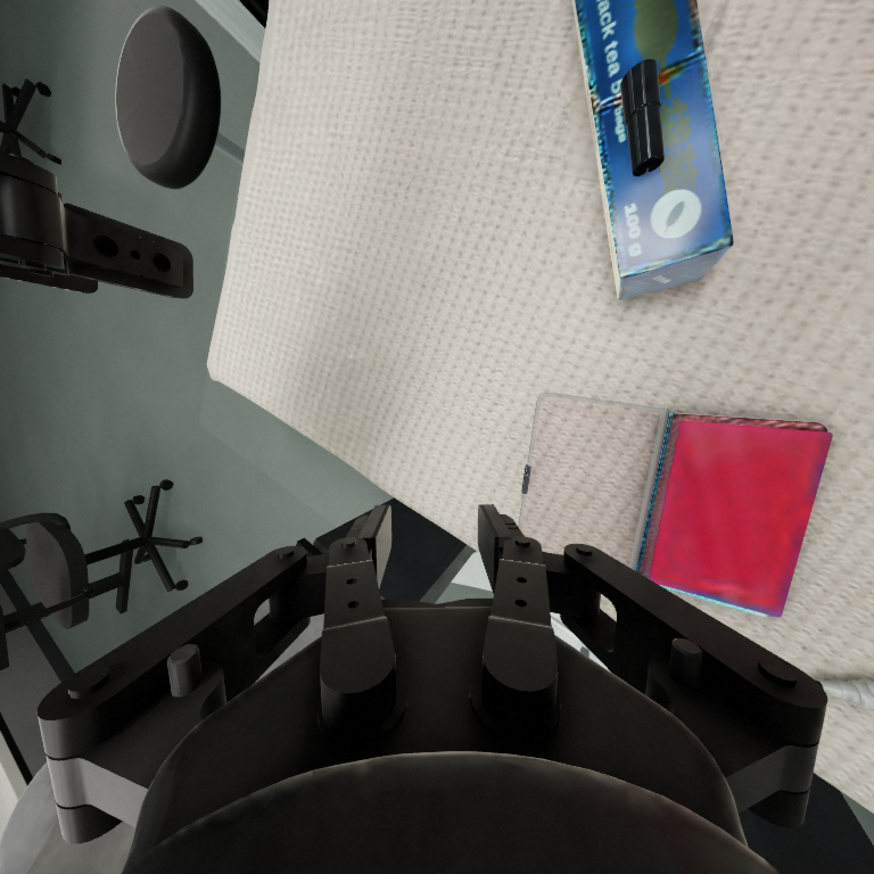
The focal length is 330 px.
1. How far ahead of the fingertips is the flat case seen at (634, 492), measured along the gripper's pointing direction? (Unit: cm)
7.0
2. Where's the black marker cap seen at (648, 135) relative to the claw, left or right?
right
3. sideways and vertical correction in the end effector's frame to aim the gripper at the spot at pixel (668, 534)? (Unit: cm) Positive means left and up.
[-15.9, -3.4]
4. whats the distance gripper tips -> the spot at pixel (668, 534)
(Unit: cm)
17.4
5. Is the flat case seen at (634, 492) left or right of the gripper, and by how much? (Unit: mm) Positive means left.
-136
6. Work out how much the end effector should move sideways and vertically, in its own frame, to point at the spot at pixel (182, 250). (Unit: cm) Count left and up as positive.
[10.7, 12.1]
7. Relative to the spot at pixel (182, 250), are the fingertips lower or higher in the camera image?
Lower.
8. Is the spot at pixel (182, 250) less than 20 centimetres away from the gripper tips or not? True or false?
True.
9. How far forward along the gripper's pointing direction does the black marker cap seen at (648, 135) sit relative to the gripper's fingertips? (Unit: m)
0.037
